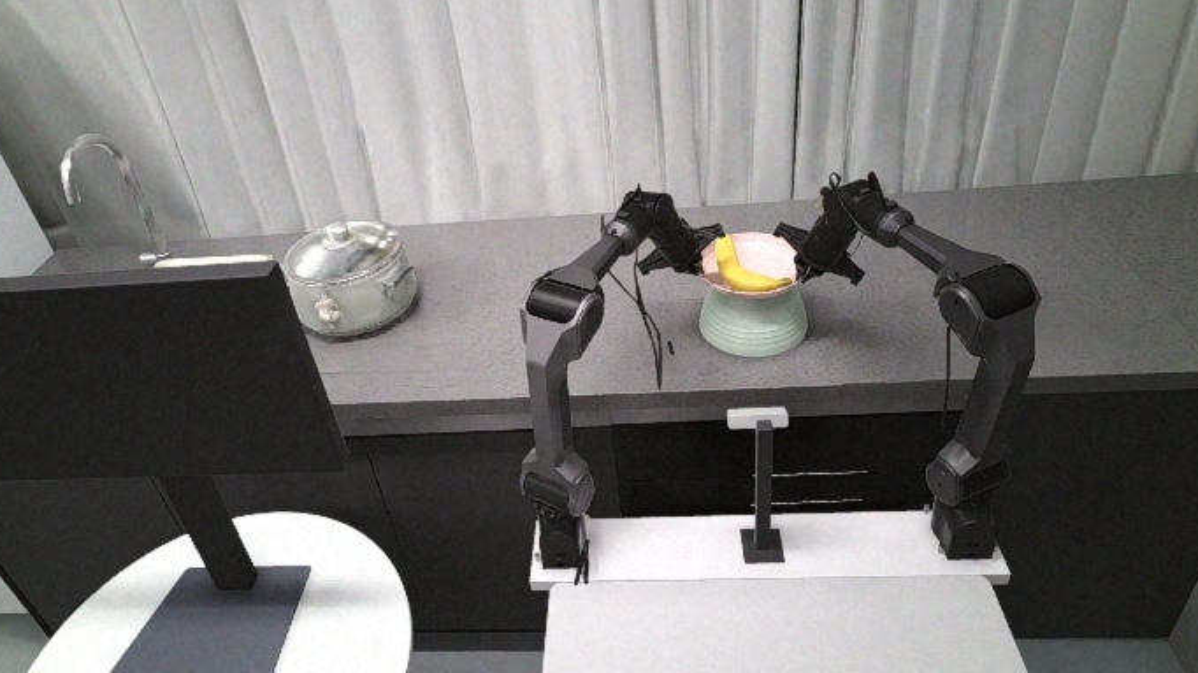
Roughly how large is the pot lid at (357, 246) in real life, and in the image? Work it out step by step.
Physical span ≈ 23.2 cm
Endpoints: (284, 271), (400, 232)
Apparent span = √((400 - 284)² + (271 - 232)²) = 122 px
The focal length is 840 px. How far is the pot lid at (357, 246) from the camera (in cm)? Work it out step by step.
Depth = focal length × physical span / apparent span = 840 × 23.2 / 122 = 159.7 cm
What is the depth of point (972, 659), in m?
1.07
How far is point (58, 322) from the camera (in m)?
1.01
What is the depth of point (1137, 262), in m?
1.53
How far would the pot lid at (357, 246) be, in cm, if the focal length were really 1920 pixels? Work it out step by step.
Depth = focal length × physical span / apparent span = 1920 × 23.2 / 122 = 365.1 cm
